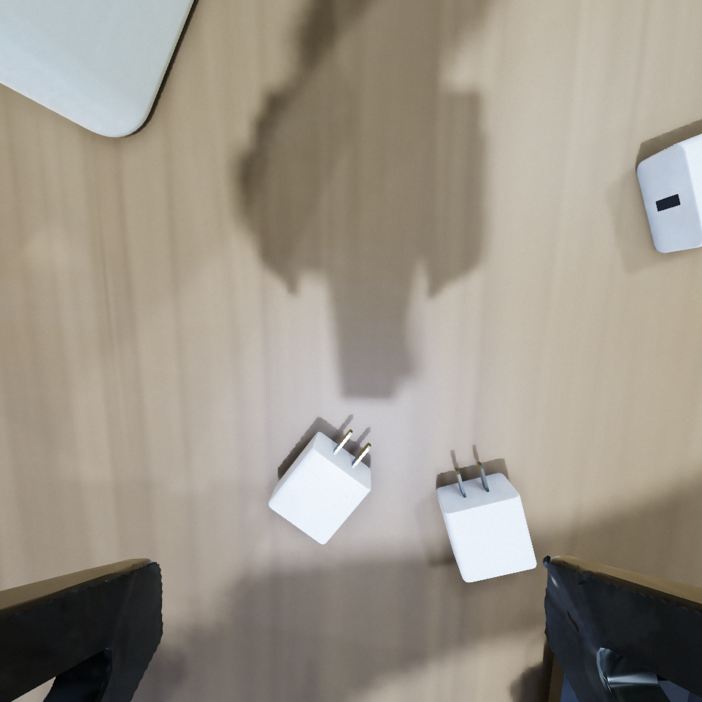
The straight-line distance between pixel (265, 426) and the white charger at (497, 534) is 13.9 centimeters.
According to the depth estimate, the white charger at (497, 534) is 18.0 centimeters from the camera.
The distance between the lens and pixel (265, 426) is 20.5 centimeters.
